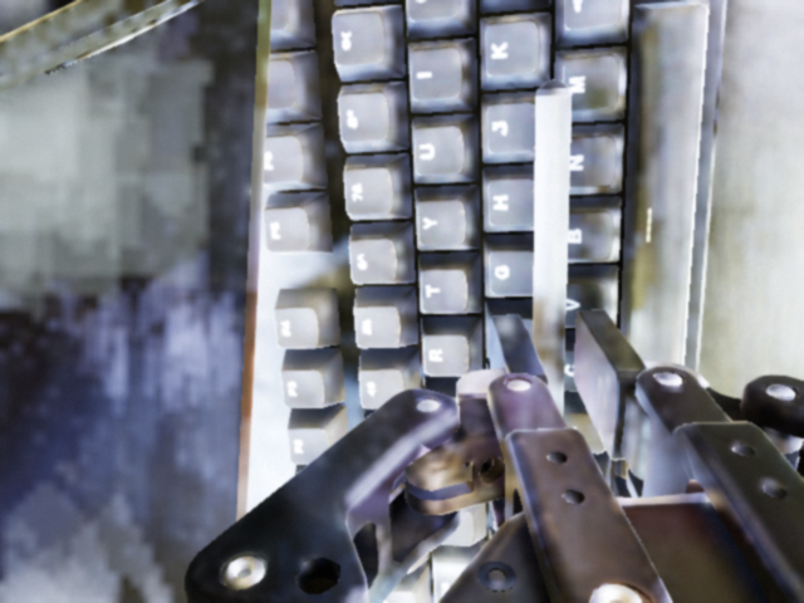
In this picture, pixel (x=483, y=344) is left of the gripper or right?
Left, no doubt.
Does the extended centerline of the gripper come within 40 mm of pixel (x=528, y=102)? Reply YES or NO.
NO
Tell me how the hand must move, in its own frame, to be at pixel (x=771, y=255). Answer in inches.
It's 2.8 in right, 0.7 in up and 1.1 in forward in the gripper's frame.
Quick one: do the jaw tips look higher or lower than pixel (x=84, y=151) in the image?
The jaw tips are lower in the image.
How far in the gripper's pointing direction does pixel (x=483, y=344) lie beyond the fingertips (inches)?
Still 0.7 in.
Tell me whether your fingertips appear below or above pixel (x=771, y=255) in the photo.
The fingertips appear below pixel (x=771, y=255) in the photo.
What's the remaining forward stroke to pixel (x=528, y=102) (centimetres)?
1.2 cm.
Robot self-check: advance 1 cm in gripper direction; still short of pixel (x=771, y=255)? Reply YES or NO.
YES
